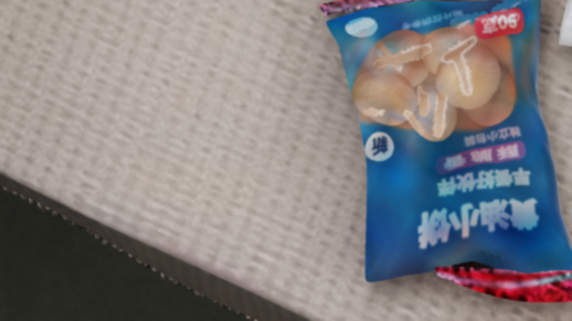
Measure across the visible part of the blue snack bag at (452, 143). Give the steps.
Actual size ≈ 10.2 cm
Opposite edges: (365, 156), (546, 130)
Size in the image = √((546 − 365)² + (156 − 130)²) = 183 px
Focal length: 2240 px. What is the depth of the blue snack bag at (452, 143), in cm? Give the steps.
Depth = focal length × actual size / size in the image = 2240 × 10.2 / 183 = 124.9 cm
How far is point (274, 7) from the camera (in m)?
1.259
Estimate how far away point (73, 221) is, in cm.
135.1
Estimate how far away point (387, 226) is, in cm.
120.8
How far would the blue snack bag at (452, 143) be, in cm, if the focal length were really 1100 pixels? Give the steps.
Depth = focal length × actual size / size in the image = 1100 × 10.2 / 183 = 61.3 cm
